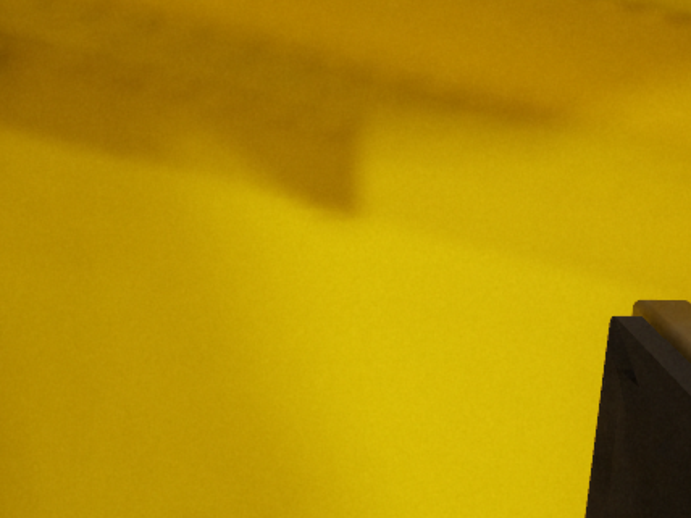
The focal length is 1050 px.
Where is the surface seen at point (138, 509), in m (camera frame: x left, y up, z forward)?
(0.030, -0.036, 0.151)

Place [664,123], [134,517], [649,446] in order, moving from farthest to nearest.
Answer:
1. [134,517]
2. [664,123]
3. [649,446]

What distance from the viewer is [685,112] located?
0.409ft

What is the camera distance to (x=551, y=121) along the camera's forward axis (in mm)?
135

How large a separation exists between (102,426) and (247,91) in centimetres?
5.2

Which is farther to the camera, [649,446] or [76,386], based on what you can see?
[76,386]

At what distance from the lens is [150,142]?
137 millimetres

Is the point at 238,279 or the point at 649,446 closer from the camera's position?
the point at 649,446

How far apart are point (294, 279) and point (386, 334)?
0.049 feet

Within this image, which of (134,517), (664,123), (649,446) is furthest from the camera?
(134,517)

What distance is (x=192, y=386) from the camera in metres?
0.147

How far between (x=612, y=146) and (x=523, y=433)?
43 millimetres

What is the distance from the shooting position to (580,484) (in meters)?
0.154

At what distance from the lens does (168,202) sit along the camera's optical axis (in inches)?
5.49

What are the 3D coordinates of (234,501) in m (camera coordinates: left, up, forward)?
(0.016, -0.035, 0.152)

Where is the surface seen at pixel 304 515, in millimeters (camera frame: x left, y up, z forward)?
(6, -38, 153)

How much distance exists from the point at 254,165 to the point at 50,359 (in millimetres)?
39

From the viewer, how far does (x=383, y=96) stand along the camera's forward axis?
13.5 cm

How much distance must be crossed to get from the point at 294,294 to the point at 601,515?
7.4cm

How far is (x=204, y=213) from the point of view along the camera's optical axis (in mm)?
140

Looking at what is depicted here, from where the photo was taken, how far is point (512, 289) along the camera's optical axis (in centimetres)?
14.5

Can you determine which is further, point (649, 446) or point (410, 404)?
point (410, 404)

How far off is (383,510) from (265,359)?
29 mm
